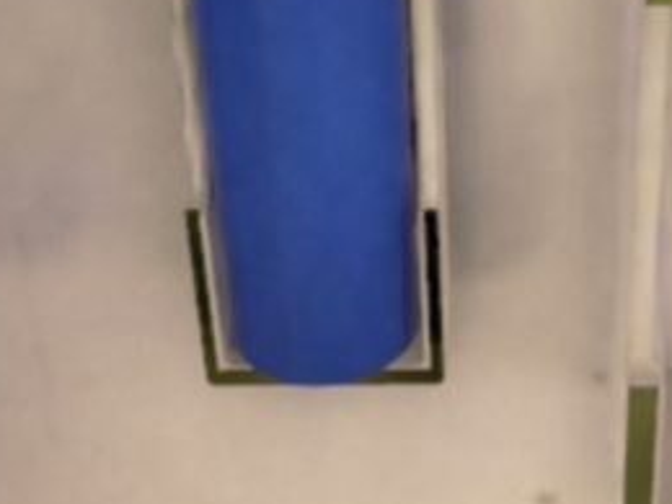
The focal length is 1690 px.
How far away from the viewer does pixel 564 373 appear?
0.476 ft

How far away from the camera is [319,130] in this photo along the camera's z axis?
0.115 m

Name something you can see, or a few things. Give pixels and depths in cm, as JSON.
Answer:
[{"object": "thin blue cylinder", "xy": [293, 262], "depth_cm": 12.1}]

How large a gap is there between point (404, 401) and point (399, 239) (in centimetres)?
2.8

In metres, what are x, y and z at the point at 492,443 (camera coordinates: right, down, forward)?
(0.014, 0.017, 0.150)

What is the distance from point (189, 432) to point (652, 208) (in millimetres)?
55

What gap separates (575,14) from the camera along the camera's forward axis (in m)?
0.124

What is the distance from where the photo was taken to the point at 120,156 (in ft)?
0.444

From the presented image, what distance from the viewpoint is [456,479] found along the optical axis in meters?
0.153

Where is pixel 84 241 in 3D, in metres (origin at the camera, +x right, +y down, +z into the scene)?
(-0.020, -0.001, 0.141)

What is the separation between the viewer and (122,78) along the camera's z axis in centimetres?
13.1

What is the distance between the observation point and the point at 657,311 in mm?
119

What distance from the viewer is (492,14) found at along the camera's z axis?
0.409ft
